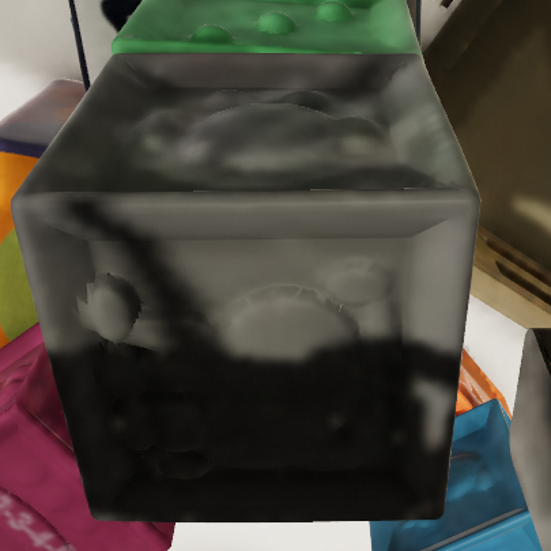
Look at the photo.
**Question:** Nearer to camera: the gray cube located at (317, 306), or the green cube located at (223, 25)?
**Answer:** gray cube

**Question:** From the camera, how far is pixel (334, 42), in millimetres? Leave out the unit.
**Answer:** 152

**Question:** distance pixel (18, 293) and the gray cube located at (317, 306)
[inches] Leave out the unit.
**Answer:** 5.6

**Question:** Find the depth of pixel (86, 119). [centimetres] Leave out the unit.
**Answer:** 11.2

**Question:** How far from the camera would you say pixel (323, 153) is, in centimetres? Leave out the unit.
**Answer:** 10.6

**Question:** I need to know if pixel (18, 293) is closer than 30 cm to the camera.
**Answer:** yes

